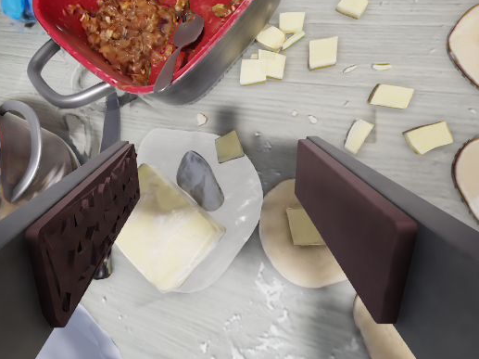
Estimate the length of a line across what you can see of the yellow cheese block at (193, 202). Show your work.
Physical size ≈ 16.7 cm
Edge pixels: (171, 291), (211, 133)
Size in pixels = √((211 − 171)² + (291 − 133)²) = 163 px
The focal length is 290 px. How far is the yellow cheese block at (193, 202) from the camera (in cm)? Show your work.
Depth = focal length × physical size ÷ size in pixels = 290 × 16.7 ÷ 163 = 29.7 cm
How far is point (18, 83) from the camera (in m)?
0.451
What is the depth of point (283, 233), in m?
0.276
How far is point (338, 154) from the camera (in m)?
0.073
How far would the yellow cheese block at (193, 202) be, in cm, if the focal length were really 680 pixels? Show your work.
Depth = focal length × physical size ÷ size in pixels = 680 × 16.7 ÷ 163 = 69.7 cm
